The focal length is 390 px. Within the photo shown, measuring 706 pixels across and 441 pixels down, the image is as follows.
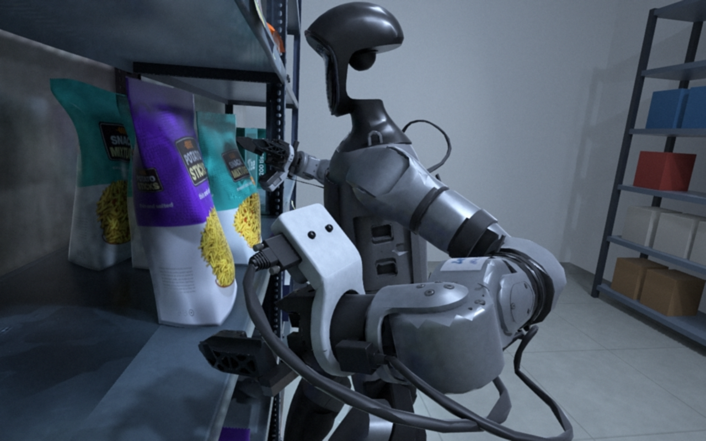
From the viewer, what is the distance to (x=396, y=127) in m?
0.580

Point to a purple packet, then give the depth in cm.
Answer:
(165, 164), 39.9 cm

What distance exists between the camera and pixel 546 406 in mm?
1668

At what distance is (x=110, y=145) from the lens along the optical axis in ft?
2.001

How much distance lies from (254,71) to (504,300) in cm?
93.0

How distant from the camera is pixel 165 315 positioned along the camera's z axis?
0.455 m

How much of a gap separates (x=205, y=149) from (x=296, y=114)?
1620 mm

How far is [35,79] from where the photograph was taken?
2.218ft

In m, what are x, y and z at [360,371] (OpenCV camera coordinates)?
(0.005, 0.087, 0.224)

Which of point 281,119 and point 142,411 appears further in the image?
point 281,119

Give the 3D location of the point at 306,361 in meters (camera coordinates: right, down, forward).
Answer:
(-0.032, 0.096, 0.265)

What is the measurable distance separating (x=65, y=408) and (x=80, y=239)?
37.3 cm

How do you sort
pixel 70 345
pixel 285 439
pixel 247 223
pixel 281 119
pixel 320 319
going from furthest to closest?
pixel 281 119
pixel 285 439
pixel 247 223
pixel 70 345
pixel 320 319

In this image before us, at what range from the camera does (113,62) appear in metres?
0.866

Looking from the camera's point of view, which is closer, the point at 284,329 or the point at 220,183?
the point at 220,183

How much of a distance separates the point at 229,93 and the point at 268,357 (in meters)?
1.656

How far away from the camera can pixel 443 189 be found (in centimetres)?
43.3

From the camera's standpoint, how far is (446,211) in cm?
41.3
